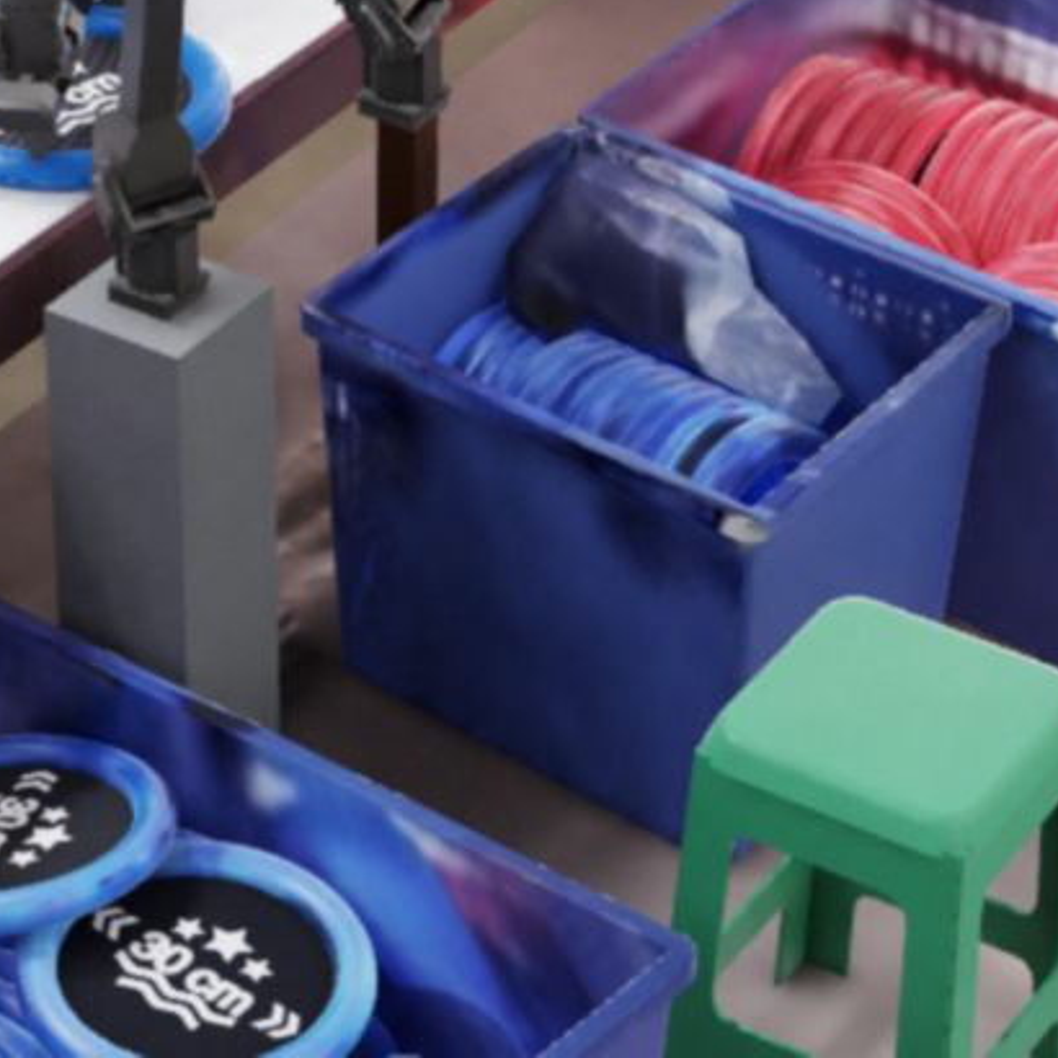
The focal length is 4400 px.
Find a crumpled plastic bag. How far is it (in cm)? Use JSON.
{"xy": [628, 269], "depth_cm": 449.8}
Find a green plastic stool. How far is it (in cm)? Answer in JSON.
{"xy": [847, 747], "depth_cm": 369.2}
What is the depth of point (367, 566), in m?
4.432
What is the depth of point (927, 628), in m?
3.829
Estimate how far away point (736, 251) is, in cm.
446.1
